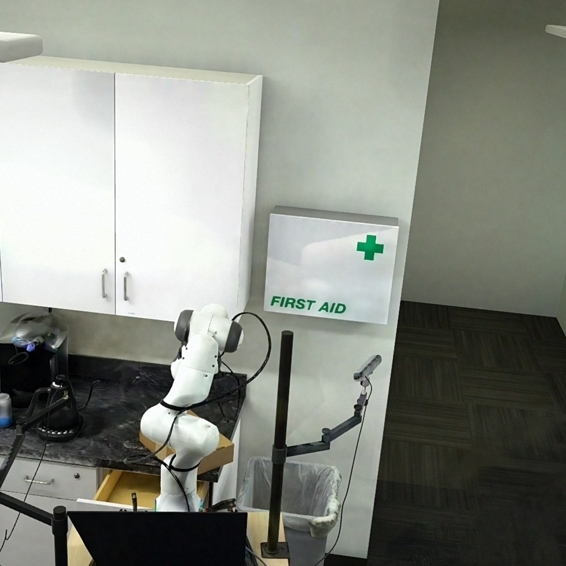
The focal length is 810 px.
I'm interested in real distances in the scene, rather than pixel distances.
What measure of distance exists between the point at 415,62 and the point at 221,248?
0.99m

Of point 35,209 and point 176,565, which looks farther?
point 35,209

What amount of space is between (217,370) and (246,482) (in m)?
0.55

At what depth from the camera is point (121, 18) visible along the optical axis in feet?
10.06

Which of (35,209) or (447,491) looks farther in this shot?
(447,491)

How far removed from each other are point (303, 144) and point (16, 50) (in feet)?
5.09

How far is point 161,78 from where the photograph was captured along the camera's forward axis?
280.0cm

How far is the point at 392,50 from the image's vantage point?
298.3cm

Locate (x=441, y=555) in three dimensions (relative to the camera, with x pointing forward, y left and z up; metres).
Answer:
(3.951, -0.772, -1.327)

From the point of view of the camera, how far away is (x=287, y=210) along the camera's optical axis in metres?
3.17

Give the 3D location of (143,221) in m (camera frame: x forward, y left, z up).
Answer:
(2.987, 0.513, 0.226)

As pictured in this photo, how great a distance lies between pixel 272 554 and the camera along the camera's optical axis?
8.338 ft

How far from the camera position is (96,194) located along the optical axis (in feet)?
9.76

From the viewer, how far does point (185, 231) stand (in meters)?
2.98

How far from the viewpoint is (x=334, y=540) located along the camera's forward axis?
3.76 m

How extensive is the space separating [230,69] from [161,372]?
1327 millimetres

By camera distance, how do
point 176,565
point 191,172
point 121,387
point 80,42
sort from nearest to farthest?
1. point 176,565
2. point 191,172
3. point 80,42
4. point 121,387

